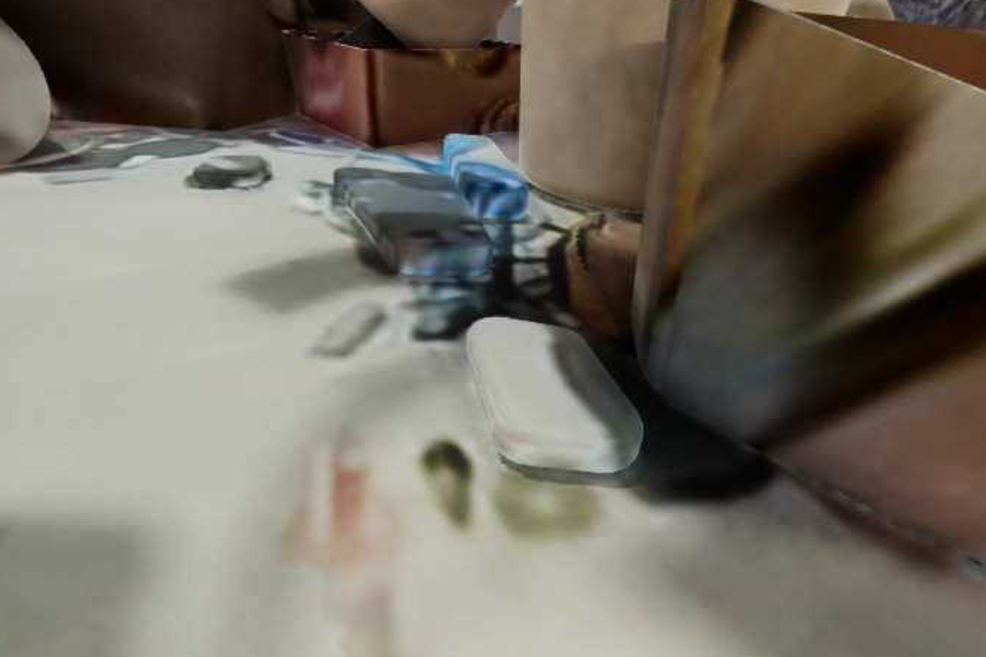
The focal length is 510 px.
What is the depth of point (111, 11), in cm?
27.1
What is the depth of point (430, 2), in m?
0.233
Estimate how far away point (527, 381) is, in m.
0.082
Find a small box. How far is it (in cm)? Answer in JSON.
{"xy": [356, 77], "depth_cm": 24.3}
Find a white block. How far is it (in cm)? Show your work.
Pixel: (571, 392)
Edges: (476, 387), (631, 403)
Apparent span = √((631 − 476)² + (403 − 387)²) = 156 px
Actual span ≈ 2.5 cm
Depth = focal length × actual span / apparent span = 510 × 2.5 / 156 = 8.2 cm
